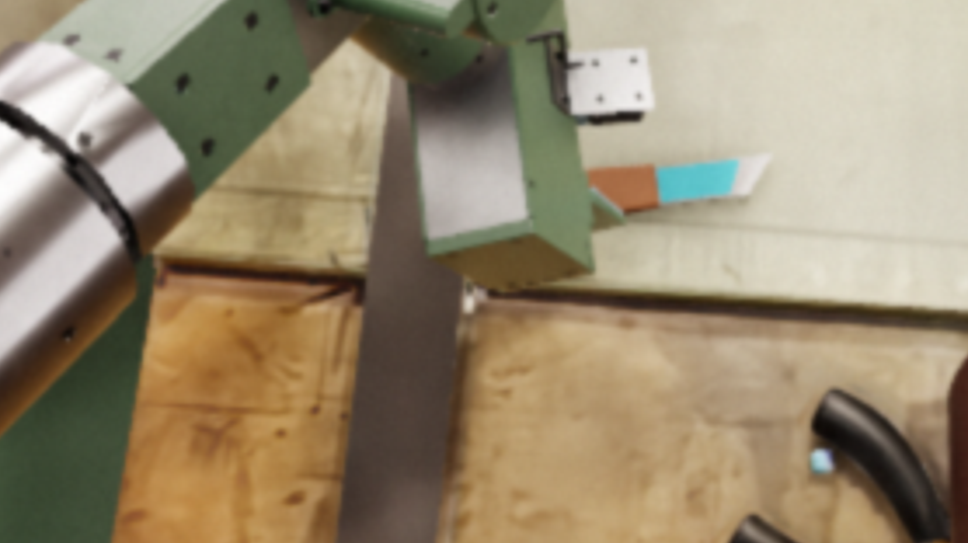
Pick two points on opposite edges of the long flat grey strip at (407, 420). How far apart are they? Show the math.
True size ≈ 4.8 cm
Opposite edges: (352, 414), (449, 425)
Apparent size = √((449 − 352)² + (425 − 414)²) = 98 px
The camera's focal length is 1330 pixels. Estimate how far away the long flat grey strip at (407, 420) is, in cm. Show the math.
Distance from the camera = focal length × true size / apparent size = 1330 × 4.8 / 98 = 65.1 cm
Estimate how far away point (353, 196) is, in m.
0.68
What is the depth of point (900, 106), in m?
0.71
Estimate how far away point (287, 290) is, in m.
0.69
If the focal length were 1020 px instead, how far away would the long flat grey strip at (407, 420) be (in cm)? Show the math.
Distance from the camera = focal length × true size / apparent size = 1020 × 4.8 / 98 = 50.0 cm
